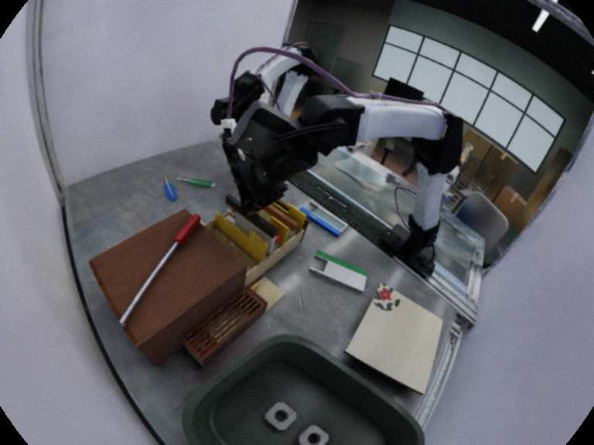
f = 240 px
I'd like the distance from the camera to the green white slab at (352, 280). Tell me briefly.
Close to 21.8 inches.

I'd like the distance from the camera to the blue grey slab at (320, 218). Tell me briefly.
Close to 27.5 inches.

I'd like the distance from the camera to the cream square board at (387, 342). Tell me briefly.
Close to 16.3 inches.

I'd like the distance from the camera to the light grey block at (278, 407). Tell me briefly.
Close to 12.0 inches.

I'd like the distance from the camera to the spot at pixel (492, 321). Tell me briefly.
Close to 18.3 inches.

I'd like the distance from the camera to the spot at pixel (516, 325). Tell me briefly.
Close to 13.6 inches.

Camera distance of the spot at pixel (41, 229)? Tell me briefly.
The camera is 11.9 inches from the spot at pixel (41, 229).

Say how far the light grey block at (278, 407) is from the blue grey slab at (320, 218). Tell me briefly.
I'd say 20.1 inches.

